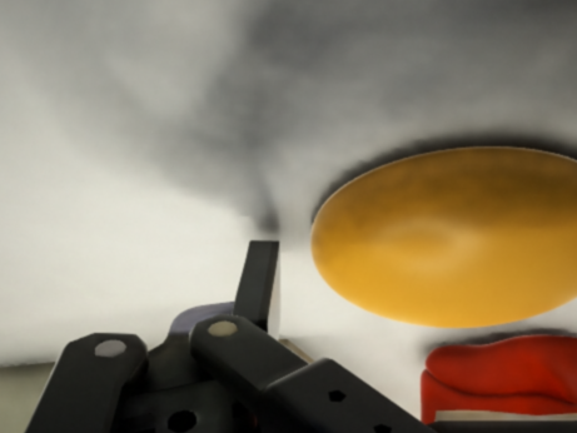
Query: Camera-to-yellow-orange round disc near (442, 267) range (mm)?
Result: 132 mm
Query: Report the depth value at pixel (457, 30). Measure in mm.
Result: 100 mm
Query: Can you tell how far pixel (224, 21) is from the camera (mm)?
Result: 101 mm
